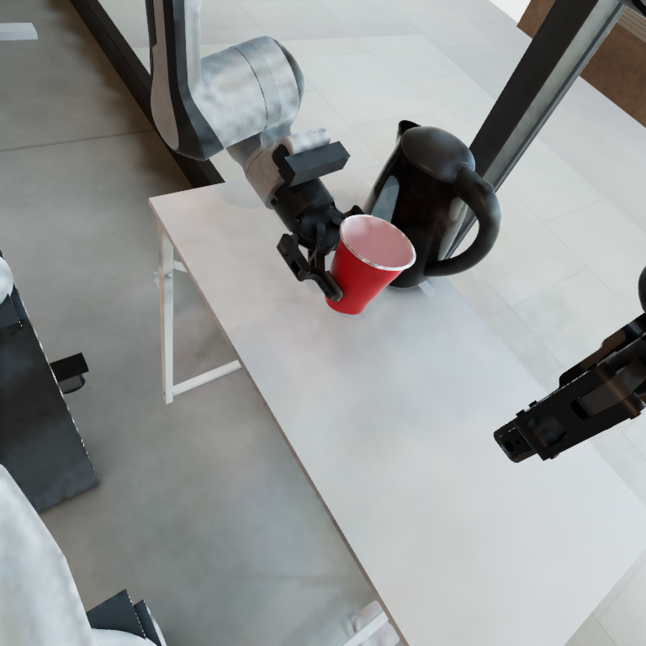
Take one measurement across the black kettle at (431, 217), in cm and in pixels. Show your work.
Real size: about 23.0 cm
Endpoints: (400, 288), (464, 143)
Size in pixels = sqrt((464 - 400)^2 + (288 - 143)^2) = 158 px
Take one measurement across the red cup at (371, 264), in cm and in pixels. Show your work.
Real size: about 12.7 cm
Endpoints: (360, 312), (383, 219)
Size in pixels = sqrt((383 - 360)^2 + (312 - 219)^2) = 96 px
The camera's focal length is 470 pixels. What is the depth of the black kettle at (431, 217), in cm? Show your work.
Depth = focal length * real size / size in pixels = 470 * 23.0 / 158 = 68.4 cm
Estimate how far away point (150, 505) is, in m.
1.173
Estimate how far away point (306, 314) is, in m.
0.699
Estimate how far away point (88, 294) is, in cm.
145.4
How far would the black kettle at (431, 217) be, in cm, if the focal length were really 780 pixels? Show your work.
Depth = focal length * real size / size in pixels = 780 * 23.0 / 158 = 113.5 cm
